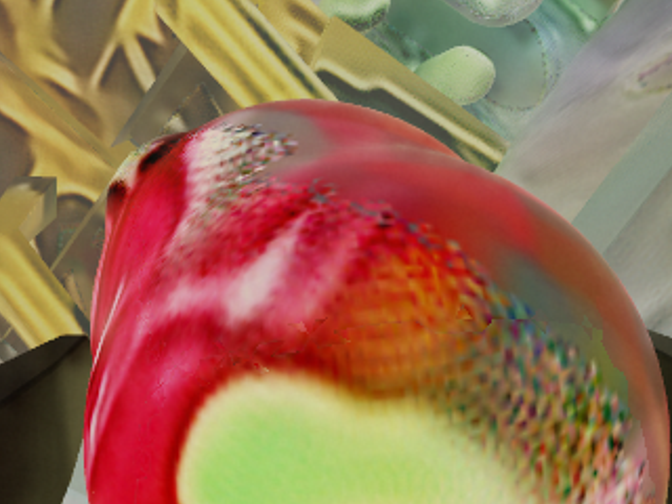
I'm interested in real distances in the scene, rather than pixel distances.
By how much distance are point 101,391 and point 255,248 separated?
2.6 centimetres

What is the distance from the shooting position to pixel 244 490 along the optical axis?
2.64 inches

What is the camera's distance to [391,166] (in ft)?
0.27

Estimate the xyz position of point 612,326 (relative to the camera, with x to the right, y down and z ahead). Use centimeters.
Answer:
(3.0, 0.8, 7.6)

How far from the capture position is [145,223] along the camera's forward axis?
0.300 feet

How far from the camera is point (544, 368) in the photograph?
69 millimetres

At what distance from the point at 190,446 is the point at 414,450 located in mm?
22

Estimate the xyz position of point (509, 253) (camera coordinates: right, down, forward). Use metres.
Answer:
(0.018, 0.000, 0.074)

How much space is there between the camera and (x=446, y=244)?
0.07 metres

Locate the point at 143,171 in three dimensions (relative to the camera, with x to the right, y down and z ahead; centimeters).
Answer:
(-2.8, -1.2, 10.1)

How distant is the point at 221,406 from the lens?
0.226ft

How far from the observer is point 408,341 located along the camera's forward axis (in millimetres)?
67

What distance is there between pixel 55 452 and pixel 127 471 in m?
0.02

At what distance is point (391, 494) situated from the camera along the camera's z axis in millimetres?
65

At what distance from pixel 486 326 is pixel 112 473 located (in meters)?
0.04

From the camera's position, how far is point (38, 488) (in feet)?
0.29

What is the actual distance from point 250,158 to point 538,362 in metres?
0.04
